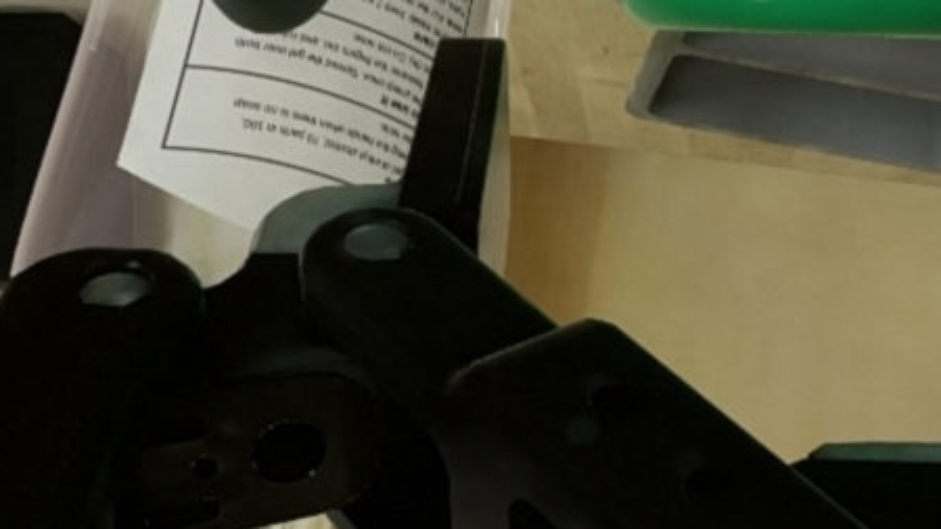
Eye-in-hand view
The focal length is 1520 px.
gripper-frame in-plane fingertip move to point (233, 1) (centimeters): left 8.2, then down 1.1
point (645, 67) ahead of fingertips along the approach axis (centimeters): 28.3
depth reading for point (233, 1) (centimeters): 21.5
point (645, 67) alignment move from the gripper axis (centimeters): left 1.9, then down 13.8
